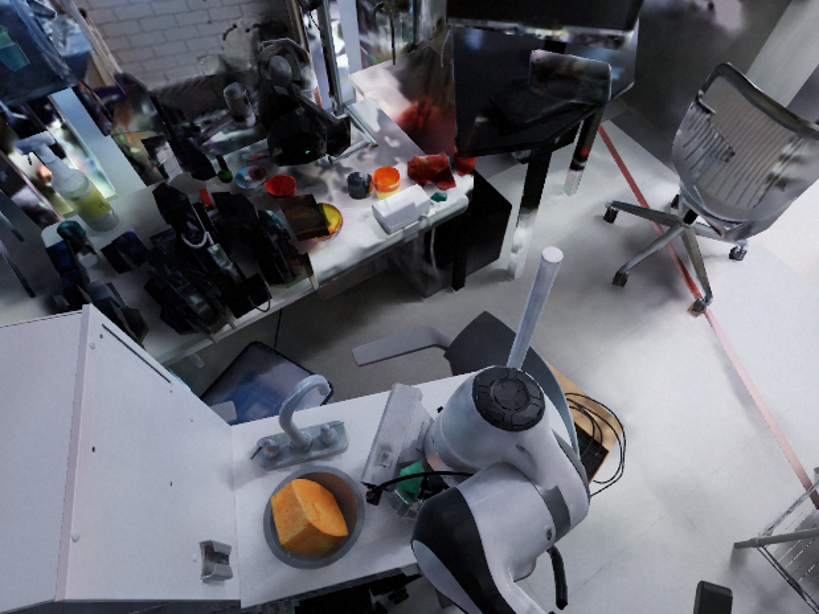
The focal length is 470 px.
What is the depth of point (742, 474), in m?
1.73
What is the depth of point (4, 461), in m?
0.42
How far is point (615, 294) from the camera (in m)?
2.07
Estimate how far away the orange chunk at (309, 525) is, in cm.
78.1
